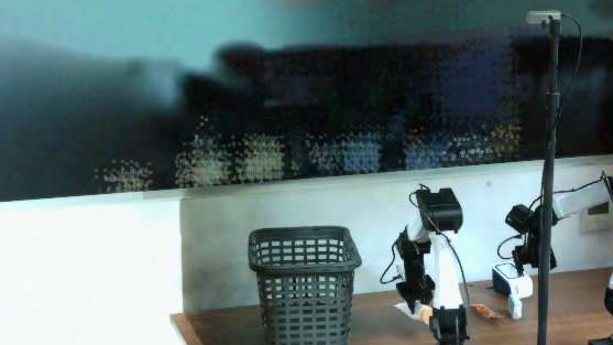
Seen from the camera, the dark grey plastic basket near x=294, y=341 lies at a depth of 2.73 m.
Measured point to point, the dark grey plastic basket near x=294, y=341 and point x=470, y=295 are 0.80 m apart.
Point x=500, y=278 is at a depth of 3.27 m.
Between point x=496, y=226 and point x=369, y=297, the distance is 0.51 m.
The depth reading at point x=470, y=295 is 3.29 m.
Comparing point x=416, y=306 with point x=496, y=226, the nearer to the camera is point x=416, y=306.
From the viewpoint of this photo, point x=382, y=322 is 3.05 m away.
